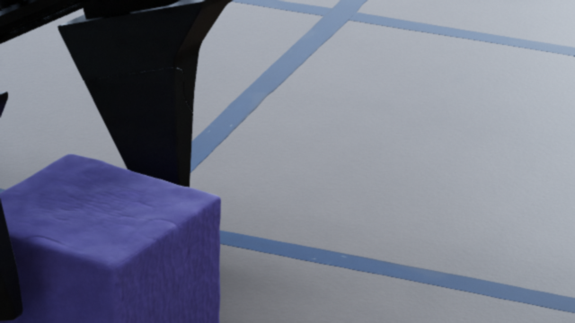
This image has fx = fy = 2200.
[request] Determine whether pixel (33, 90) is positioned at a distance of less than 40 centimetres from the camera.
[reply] no
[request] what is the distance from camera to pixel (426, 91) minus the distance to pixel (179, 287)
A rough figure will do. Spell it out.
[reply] twenty-five centimetres
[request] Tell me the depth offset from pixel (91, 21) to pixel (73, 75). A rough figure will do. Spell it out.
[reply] twenty-two centimetres
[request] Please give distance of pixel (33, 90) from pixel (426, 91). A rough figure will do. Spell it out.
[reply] seventeen centimetres
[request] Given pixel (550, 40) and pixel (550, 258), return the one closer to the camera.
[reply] pixel (550, 258)
